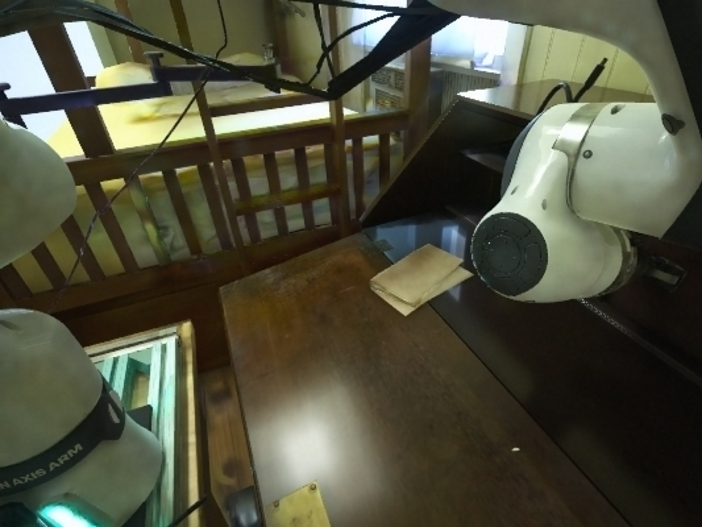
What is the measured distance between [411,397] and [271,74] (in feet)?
1.824

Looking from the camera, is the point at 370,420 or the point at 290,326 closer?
the point at 370,420

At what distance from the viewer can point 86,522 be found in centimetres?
36.6

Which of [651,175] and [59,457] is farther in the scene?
[59,457]

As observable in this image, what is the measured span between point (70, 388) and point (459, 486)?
398mm

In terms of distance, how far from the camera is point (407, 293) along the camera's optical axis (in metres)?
0.644

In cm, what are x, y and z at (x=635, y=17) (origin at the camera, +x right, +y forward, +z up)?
(12.6, 16.5, 10.9)

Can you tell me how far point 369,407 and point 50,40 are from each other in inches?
42.32

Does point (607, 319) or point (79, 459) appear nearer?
point (79, 459)

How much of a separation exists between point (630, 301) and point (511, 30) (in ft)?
2.438

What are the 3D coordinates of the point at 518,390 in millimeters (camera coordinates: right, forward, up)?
(217, 486, -165)

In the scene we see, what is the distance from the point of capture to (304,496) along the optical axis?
0.433 m

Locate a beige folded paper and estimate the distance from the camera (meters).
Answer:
[407, 290], 0.649 meters

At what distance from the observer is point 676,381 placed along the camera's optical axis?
482 millimetres

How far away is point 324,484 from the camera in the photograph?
43.9 centimetres

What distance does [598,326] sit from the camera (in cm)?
56.9

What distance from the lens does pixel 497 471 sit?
1.364 feet

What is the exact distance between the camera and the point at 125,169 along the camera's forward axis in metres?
1.063
